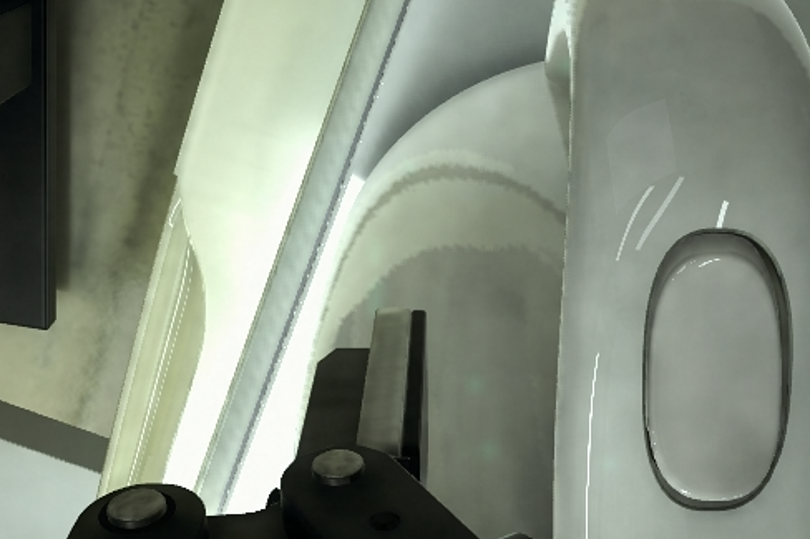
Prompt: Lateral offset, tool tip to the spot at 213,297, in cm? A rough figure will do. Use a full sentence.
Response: Lining my fingers up with the spot at 213,297 takes a sideways move of 11 cm left.

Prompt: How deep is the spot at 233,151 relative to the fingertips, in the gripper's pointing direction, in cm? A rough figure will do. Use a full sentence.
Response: Ignoring sideways offset, the spot at 233,151 is ahead of the fingertips along the approach axis by 18 cm.

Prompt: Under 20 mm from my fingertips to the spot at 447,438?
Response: No.

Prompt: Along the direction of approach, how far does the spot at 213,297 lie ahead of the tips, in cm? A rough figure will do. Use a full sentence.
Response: Moving straight along its axis, the tool tip reaches the level of the spot at 213,297 after 18 cm.

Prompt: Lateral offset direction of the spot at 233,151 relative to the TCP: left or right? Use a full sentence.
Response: To grasp the spot at 233,151, the jaws have to slide left.

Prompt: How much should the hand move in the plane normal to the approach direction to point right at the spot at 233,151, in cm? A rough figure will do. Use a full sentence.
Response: To line the gripper up with the spot at 233,151 in its own frame, it should move 10 cm left and 3 cm down.

